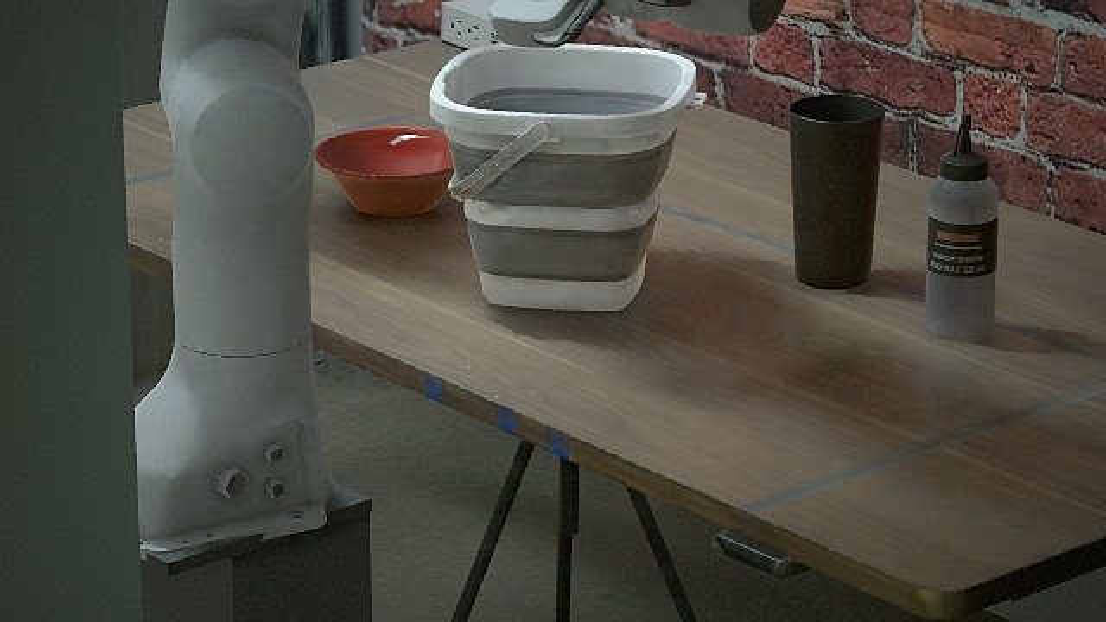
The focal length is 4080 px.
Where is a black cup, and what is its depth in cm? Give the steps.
Location: (833, 158)
Edges: (836, 95), (836, 289)
Span in the image = 289 - 95 = 194 px
Actual span ~ 18.4 cm
Depth = focal length * actual span / span in the image = 4080 * 18.4 / 194 = 387.0 cm
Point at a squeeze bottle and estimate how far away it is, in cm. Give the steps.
Location: (963, 218)
Edges: (960, 340), (963, 181)
Span in the image = sqrt((963 - 960)**2 + (340 - 181)**2) = 159 px
Actual span ~ 14.7 cm
Depth = focal length * actual span / span in the image = 4080 * 14.7 / 159 = 377.2 cm
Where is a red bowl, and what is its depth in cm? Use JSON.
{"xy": [396, 189], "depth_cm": 400.1}
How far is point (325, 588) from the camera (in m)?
3.337
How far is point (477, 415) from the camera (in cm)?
358.1
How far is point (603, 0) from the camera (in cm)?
354.6
